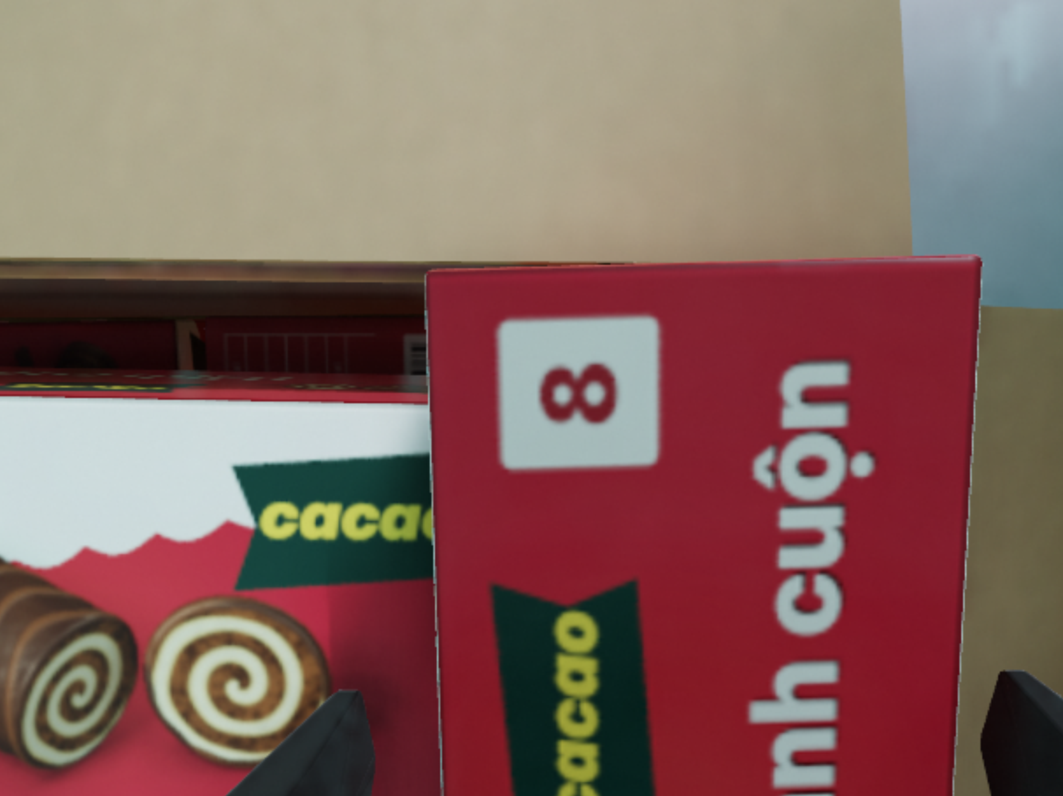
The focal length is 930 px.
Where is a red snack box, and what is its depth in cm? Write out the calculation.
Pixel: (760, 644)
Opposite edges: (435, 599), (964, 599)
Apparent size = 964 - 435 = 529 px
Actual size: about 5.9 cm
Distance = focal length * actual size / apparent size = 930 * 5.9 / 529 = 10.4 cm
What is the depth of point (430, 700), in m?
0.143
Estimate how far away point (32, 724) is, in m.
0.142
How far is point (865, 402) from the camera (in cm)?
10.0
